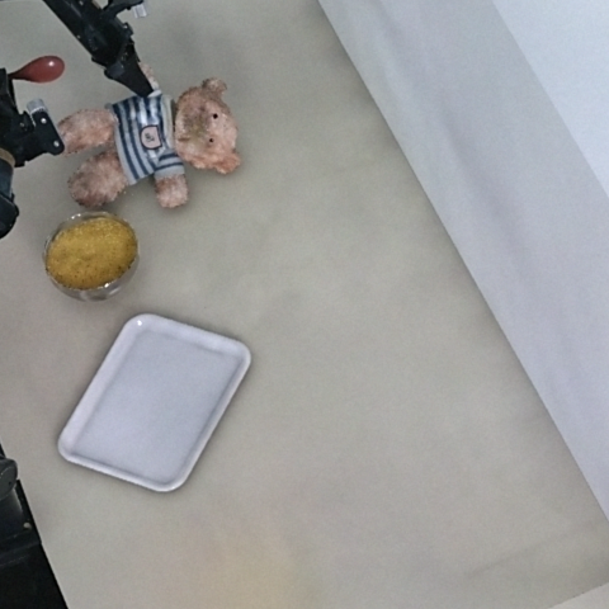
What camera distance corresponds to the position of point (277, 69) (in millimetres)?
4830

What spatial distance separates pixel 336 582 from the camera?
4.296 m

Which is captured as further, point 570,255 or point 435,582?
point 435,582

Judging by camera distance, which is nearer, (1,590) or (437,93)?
(437,93)

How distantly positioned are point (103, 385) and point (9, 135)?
21.48 inches

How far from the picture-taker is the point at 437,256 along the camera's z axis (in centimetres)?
458.4

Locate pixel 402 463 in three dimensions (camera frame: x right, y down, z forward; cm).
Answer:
(13.4, 21.7, 439.0)

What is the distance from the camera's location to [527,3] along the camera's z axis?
3481 mm

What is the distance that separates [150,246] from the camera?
15.326 ft

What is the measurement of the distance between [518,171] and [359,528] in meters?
0.661

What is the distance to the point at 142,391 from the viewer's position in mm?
4520

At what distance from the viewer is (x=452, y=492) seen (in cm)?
435.1

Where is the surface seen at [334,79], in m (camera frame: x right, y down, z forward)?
(0.044, -0.336, 4.802)

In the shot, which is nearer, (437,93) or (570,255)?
(570,255)

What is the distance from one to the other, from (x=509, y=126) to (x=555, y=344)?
394 mm

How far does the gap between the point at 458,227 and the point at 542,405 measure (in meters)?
0.282

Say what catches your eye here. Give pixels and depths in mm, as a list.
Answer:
- teddy bear [165,130]: 4681 mm
- dark red spoon [41,69]: 4181 mm
- white tray [132,404]: 4510 mm

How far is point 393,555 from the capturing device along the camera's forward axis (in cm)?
430.8
